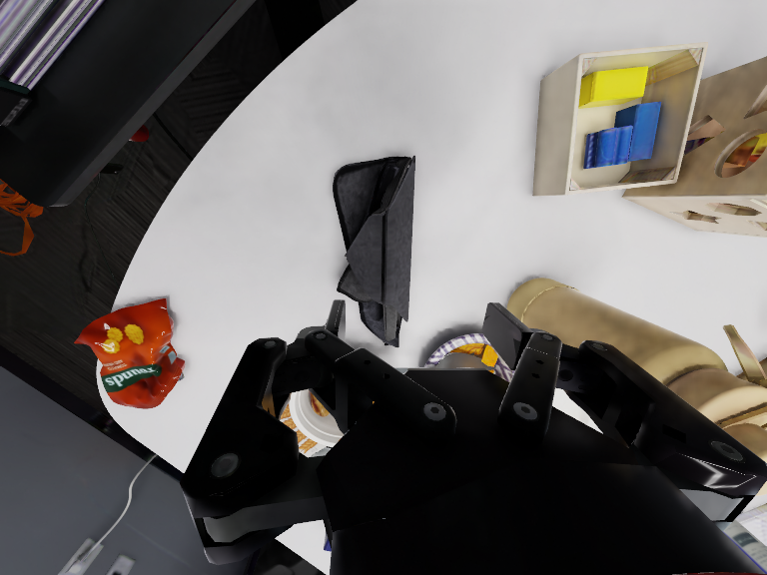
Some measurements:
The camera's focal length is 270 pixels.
| fingertip-to-long blue block seen at (637, 150) displacement | right by 297 mm; up by 107 mm; forward by 183 mm |
| hand lateral shift for the wooden tray seen at (555, 176) | right by 194 mm |
| the black cloth seen at (384, 291) lateral position vs fingertips | left by 8 mm |
| sideways move to the yellow block seen at (615, 91) | right by 253 mm |
| left-right and up-down from the tool axis to the red snack bag seen at (141, 347) | left by 332 mm; down by 134 mm |
| the blue clover block seen at (599, 148) distance from fingertips | 327 mm |
| nearer to end effector the point at (397, 4) vs the point at (437, 126) | the point at (437, 126) |
